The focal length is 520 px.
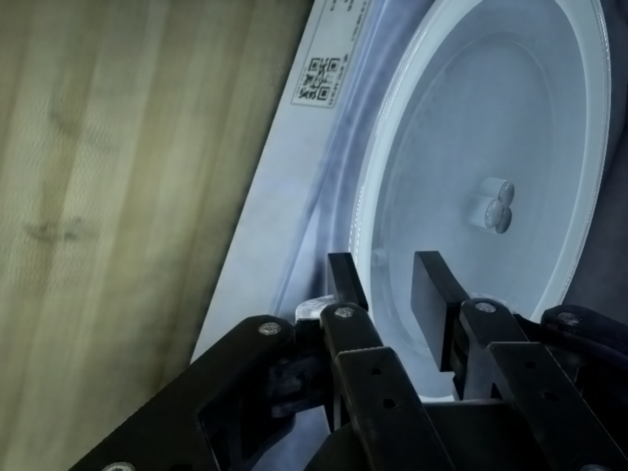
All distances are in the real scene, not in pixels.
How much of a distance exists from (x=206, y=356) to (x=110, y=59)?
0.106m

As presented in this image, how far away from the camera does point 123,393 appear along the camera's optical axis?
197 millimetres

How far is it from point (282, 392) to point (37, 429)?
4.21 inches

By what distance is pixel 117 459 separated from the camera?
83 millimetres

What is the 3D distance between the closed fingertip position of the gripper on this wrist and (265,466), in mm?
79

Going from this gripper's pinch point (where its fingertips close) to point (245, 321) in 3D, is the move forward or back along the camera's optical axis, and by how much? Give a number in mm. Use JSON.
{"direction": "back", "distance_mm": 51}

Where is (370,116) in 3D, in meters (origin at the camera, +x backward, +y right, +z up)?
(-0.206, 0.023, 0.047)

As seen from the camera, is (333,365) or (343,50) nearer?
(333,365)

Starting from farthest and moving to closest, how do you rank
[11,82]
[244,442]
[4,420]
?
[4,420]
[11,82]
[244,442]

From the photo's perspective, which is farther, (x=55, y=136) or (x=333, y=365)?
(x=55, y=136)

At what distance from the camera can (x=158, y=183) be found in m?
0.186

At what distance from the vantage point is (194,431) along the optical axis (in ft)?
0.292

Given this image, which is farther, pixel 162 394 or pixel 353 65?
pixel 353 65

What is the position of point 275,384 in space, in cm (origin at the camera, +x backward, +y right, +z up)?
(-12.0, -0.9, -3.5)

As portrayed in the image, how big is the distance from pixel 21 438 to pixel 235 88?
144 mm

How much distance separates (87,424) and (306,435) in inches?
3.17

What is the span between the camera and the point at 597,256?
0.361m

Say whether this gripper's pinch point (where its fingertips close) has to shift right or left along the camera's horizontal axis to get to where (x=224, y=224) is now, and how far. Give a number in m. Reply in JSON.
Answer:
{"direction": "left", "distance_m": 0.059}

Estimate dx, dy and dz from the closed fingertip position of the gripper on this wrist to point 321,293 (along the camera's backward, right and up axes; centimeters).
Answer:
(-1.1, -1.9, -0.6)

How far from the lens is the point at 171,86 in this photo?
0.180 metres

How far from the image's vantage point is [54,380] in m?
0.177

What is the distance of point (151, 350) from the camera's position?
0.659 ft

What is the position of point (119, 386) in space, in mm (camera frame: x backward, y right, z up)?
(-195, -73, -57)

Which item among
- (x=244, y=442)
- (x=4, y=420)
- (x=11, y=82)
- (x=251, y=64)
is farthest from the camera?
(x=251, y=64)

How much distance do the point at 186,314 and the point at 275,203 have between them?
0.211 ft

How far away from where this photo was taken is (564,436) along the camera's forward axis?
8.1 cm

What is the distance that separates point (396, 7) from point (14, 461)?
199 millimetres
